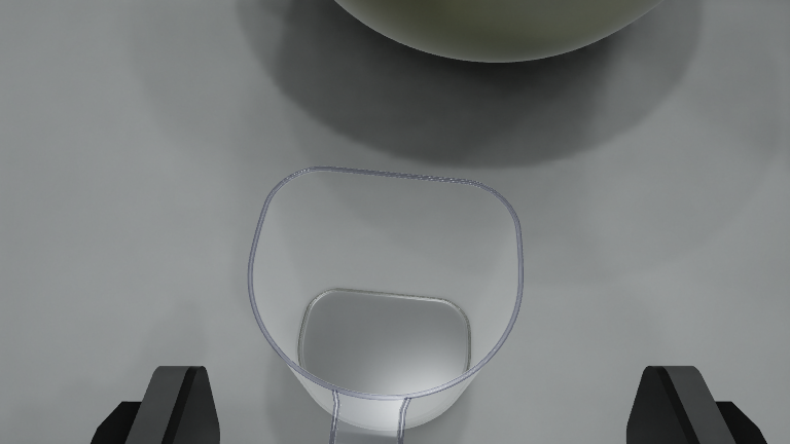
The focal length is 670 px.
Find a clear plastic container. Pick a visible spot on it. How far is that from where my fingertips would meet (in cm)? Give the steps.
Where the fingertips would meet: pixel (423, 395), depth ~ 11.4 cm
Clear plastic container: pixel (371, 337), depth ~ 23.9 cm
Ahead = object depth - fingertip depth = 23.9 - 11.4 = 12.5 cm
Right of the fingertips ~ -1.3 cm
Down from the fingertips ~ 1.2 cm
Distance = sqrt(ahead**2 + right**2 + down**2) = sqrt(12.5**2 + (-1.3)**2 + 1.2**2) = 12.6 cm
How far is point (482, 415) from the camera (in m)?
0.231
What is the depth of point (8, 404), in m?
0.230
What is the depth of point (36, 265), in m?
0.253
